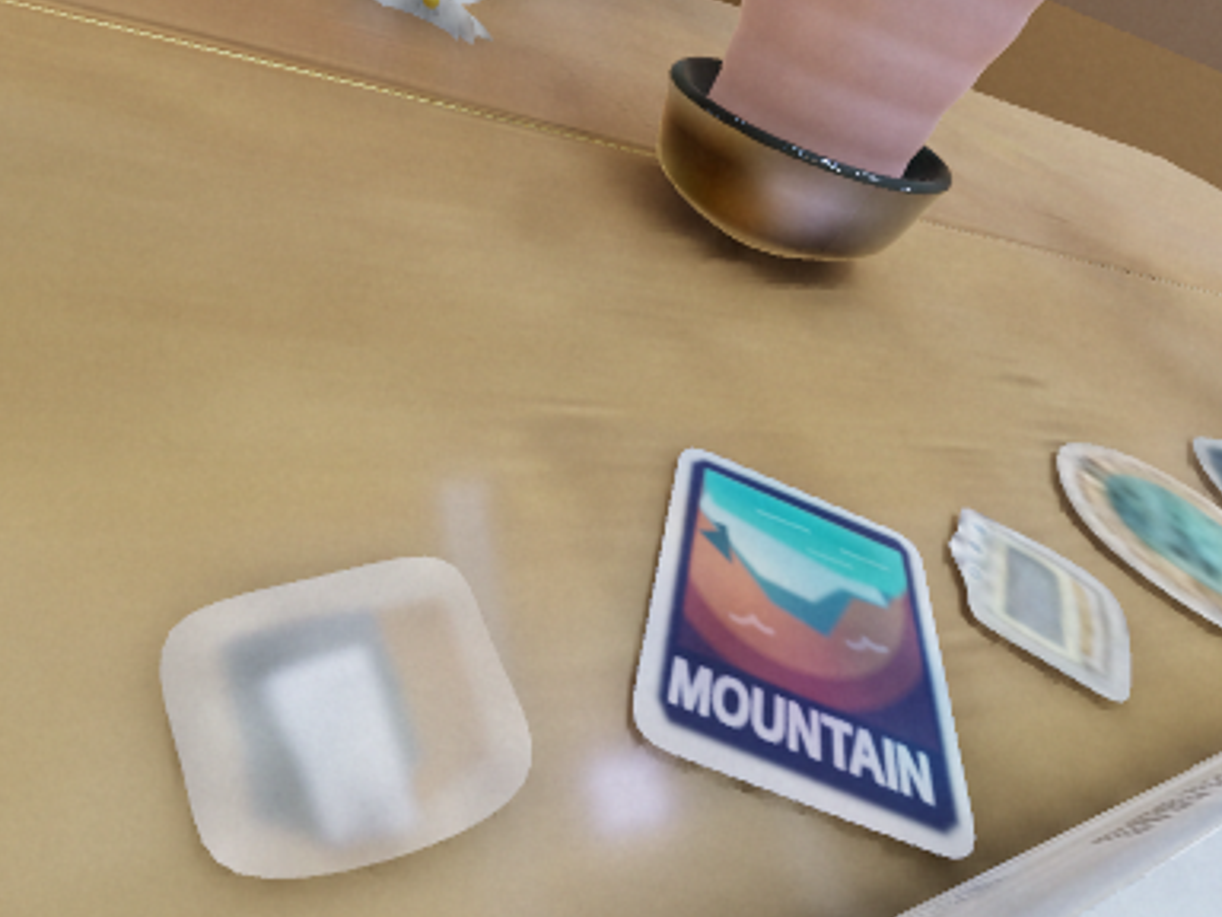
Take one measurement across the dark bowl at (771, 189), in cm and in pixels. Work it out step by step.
True size: about 7.9 cm
Edge pixels: (658, 121), (910, 225)
Size in the image = sqrt((910 - 658)^2 + (225 - 121)^2) = 273 px
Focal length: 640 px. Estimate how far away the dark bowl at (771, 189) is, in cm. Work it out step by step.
Distance from the camera = focal length * true size / size in the image = 640 * 7.9 / 273 = 18.5 cm
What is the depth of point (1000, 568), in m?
0.126
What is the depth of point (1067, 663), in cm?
11.3
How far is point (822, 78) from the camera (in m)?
0.163
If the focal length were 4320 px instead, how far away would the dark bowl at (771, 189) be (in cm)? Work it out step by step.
Distance from the camera = focal length * true size / size in the image = 4320 * 7.9 / 273 = 125.0 cm
